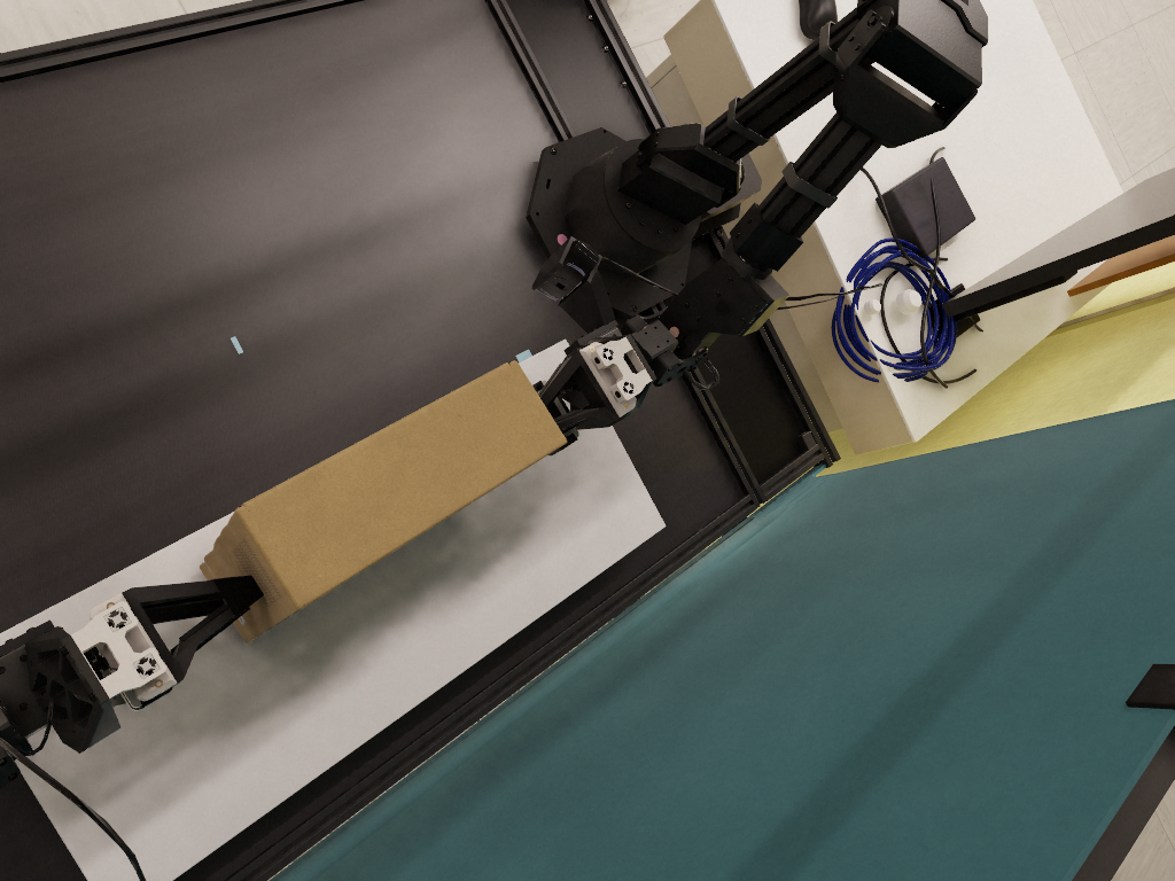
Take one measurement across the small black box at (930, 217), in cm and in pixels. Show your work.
True span ≈ 11.0 cm
Opposite edges: (909, 176), (944, 243)
Apparent span = sqrt((944 - 909)^2 + (243 - 176)^2) = 76 px
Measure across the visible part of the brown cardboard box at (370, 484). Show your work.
True span ≈ 7.0 cm
Opposite edges: (347, 448), (407, 543)
Apparent span = sqrt((407 - 347)^2 + (543 - 448)^2) = 112 px
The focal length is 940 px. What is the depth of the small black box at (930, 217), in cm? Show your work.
Depth = focal length * true span / apparent span = 940 * 11.0 / 76 = 136.1 cm
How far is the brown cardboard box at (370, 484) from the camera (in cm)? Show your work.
Depth = focal length * true span / apparent span = 940 * 7.0 / 112 = 58.8 cm
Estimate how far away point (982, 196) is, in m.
1.52
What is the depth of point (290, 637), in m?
0.74
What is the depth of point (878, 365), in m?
1.32
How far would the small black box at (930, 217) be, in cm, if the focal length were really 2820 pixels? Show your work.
Depth = focal length * true span / apparent span = 2820 * 11.0 / 76 = 408.2 cm
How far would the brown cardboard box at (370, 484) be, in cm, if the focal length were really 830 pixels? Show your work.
Depth = focal length * true span / apparent span = 830 * 7.0 / 112 = 51.9 cm
